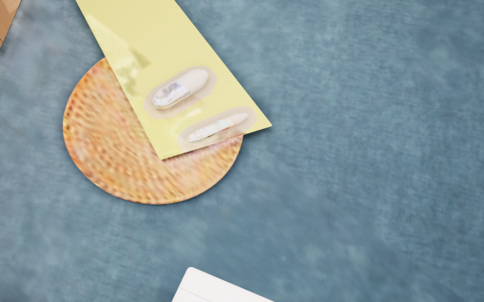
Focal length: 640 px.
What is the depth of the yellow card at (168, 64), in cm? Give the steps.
True size ≈ 9.0 cm
Edges: (122, 89), (208, 44)
Apparent size = √((208 - 122)² + (89 - 44)²) = 97 px
Distance = focal length · true size / apparent size = 640 · 9.0 / 97 = 59.4 cm
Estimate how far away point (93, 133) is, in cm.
56.0
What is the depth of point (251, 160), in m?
0.57
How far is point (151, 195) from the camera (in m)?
0.54
